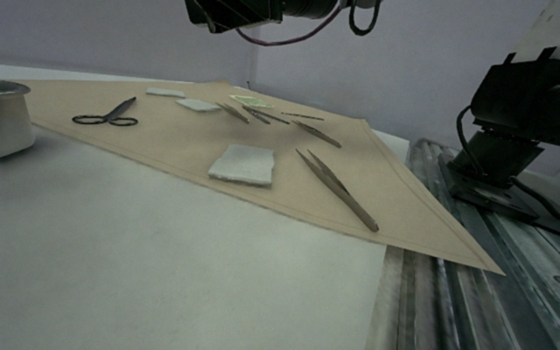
Tell me how far into the scene the metal scissors at column 110, row 118 sits, measured from the camera. (in cm) Return JSON.

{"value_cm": 19.5}

Work out how far the spot at column 155, row 281 is from the camera's viewpoint. (in cm) Return JSON.

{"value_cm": 7.4}

How big is the depth gap between the spot at column 496, row 164 and the spot at column 367, row 215? (in cm) Return JSON.

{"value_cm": 9.2}

Distance from camera to the silver tweezers at column 341, row 194: does it exceed 40 centimetres? Return JSON.

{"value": false}

How distant is the spot at column 367, row 215 from the metal scissors at column 110, row 118? (in cm) Return JSON.

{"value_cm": 29.4}

distance from camera to the spot at column 528, row 86? (in cm) Return JSON.

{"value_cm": 17.4}

